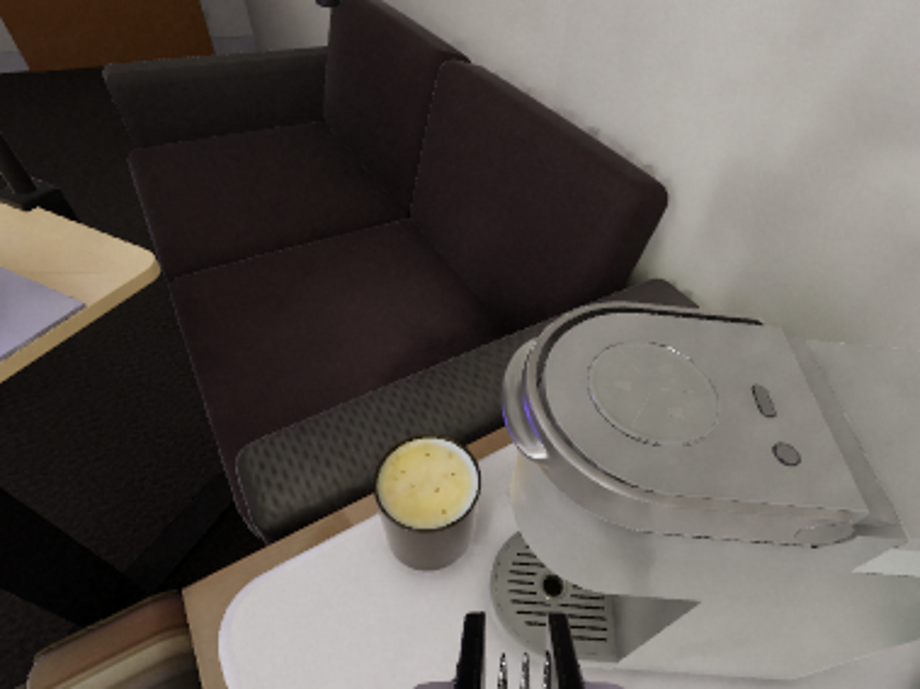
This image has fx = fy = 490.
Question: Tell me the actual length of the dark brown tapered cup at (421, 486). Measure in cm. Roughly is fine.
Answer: 12 cm

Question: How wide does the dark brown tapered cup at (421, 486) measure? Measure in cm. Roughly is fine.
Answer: 8 cm

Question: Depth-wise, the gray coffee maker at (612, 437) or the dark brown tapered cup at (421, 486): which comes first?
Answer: the gray coffee maker

